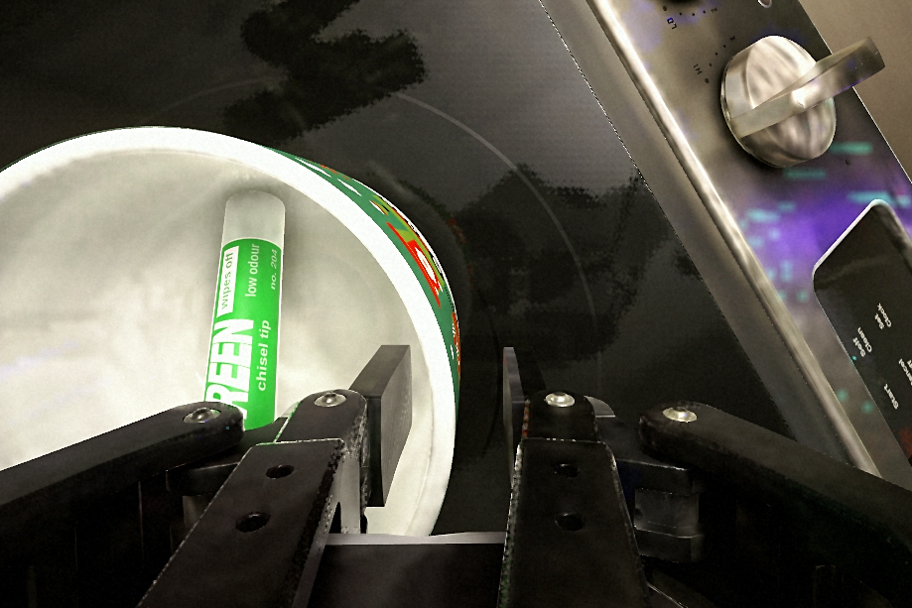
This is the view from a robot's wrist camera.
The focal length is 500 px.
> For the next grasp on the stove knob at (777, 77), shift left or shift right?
right
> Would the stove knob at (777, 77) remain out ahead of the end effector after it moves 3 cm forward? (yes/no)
yes
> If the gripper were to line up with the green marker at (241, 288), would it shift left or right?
left
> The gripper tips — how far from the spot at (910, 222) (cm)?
23.5 cm
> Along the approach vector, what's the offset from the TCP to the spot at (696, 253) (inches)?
2.4 in
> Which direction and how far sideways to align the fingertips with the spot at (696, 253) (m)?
right 0.088 m
